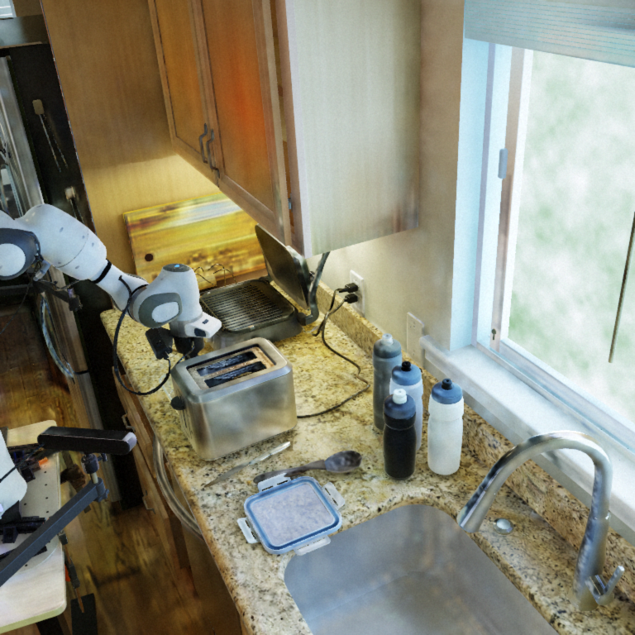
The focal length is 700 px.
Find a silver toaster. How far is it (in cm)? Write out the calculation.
Location: (206, 406)
Edges: (179, 417), (293, 379)
Size in the image = √((293 − 179)² + (417 − 379)²) = 120 px
Real size ≈ 29.1 cm
Depth = focal length × real size / size in the image = 700 × 29.1 / 120 = 169.8 cm
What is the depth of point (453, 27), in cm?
131.2
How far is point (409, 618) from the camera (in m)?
1.540
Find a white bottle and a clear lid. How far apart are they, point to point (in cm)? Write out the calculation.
White bottle: at (446, 463), depth ≈ 154.8 cm
Clear lid: at (312, 518), depth ≈ 147.7 cm
Gap across the image ≈ 31.5 cm
Depth gap = 154.8 − 147.7 = 7.1 cm
Straight-line distance = √(gap across the image² + depth gap²) = √(31.5² + 7.1²) = 32.3 cm
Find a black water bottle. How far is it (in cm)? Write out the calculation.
Location: (400, 441)
Edges: (383, 434), (416, 434)
Size in the image = 416 − 383 = 33 px
Real size ≈ 7.2 cm
Depth = focal length × real size / size in the image = 700 × 7.2 / 33 = 152.7 cm
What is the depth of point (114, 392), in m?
2.533
